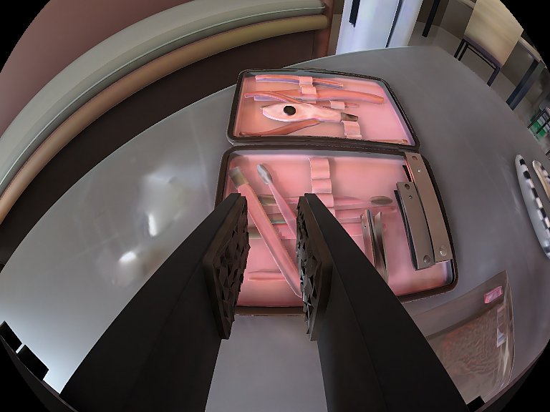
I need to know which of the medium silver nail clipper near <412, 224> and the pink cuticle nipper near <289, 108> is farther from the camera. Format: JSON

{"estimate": "pink cuticle nipper"}

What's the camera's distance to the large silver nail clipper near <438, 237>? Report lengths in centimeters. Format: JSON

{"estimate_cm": 9.9}

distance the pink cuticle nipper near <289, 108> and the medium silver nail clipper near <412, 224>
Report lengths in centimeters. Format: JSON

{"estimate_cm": 11.8}

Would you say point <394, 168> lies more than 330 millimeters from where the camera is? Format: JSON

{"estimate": false}

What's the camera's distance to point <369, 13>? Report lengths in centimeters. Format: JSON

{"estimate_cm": 38.8}

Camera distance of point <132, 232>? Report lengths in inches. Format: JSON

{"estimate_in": 4.7}

